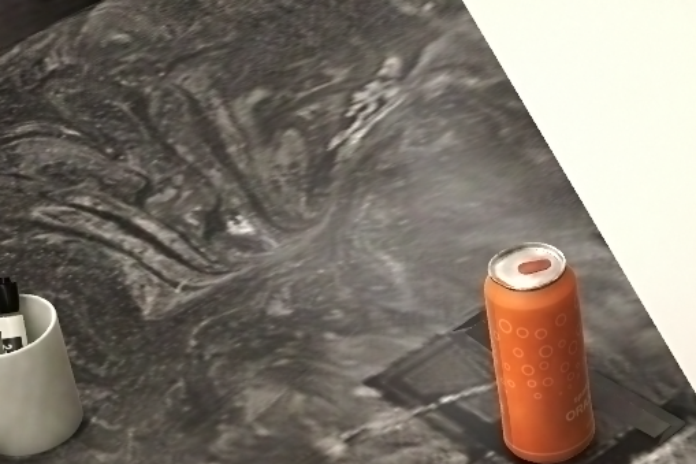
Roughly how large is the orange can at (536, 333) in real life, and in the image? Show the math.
Real span ≈ 16.1 cm
Endpoints: (525, 242), (552, 462)
Apparent span = sqrt((552 - 525)^2 + (462 - 242)^2) = 222 px
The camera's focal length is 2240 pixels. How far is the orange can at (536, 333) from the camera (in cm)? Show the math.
Depth = focal length * real span / apparent span = 2240 * 16.1 / 222 = 162.5 cm
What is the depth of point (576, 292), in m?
1.545
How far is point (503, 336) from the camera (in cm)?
154.8
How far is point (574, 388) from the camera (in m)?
1.576
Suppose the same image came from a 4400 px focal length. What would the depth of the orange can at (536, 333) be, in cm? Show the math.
Depth = focal length * real span / apparent span = 4400 * 16.1 / 222 = 319.1 cm
